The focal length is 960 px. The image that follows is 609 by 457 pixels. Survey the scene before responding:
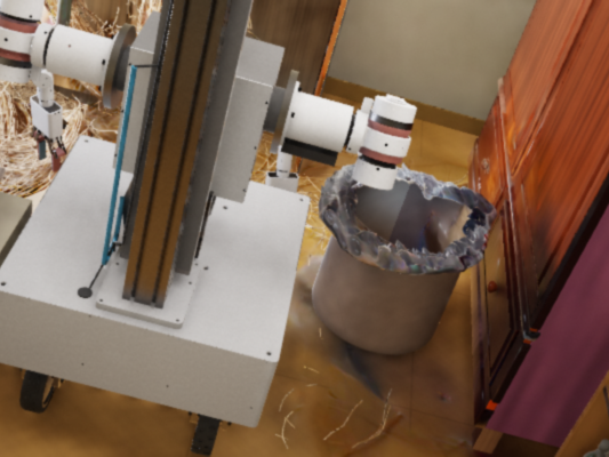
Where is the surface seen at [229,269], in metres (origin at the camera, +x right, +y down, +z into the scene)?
(-0.156, 0.084, 1.997)

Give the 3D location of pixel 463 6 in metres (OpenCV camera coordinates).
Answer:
(0.539, -0.754, 3.259)

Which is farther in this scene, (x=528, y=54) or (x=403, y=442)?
(x=528, y=54)

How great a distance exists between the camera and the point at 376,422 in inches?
90.80

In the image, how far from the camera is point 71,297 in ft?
5.982

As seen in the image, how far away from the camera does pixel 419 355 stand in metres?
2.527

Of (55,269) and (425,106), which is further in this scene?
(425,106)

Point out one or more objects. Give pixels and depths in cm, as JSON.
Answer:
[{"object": "bin", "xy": [375, 243], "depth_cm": 226.6}, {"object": "wardrobe door", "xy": [565, 191], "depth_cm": 205.4}]

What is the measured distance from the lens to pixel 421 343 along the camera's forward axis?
8.287 ft

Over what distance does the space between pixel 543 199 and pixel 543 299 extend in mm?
287

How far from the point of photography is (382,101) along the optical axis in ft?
6.050

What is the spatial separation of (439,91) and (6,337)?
2040 millimetres

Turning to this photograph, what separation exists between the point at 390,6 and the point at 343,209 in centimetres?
117.5

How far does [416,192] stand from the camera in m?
2.595

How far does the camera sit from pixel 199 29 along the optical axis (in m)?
1.483

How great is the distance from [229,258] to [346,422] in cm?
54.0

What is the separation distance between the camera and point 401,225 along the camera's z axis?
8.754 feet

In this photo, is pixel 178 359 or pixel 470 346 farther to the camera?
pixel 470 346
